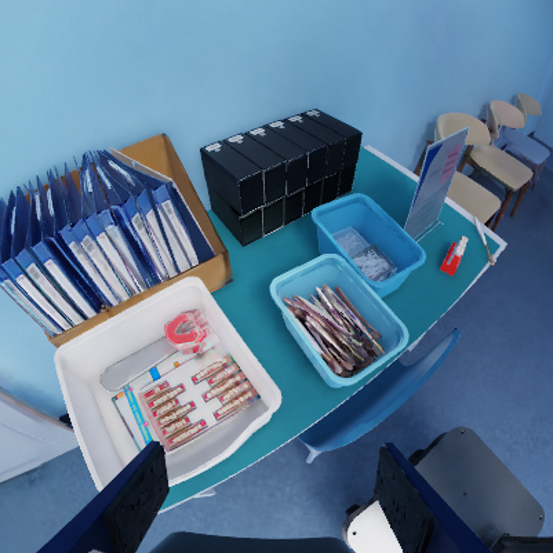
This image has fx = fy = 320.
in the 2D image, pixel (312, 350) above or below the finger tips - Above.
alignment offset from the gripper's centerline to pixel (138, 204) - 21 cm to the left / 20 cm up.
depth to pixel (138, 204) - 45 cm.
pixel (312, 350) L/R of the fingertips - Right.
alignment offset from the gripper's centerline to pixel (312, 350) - 5 cm to the right / 2 cm down.
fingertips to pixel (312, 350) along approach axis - 37 cm.
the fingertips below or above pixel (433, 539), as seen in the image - Above.
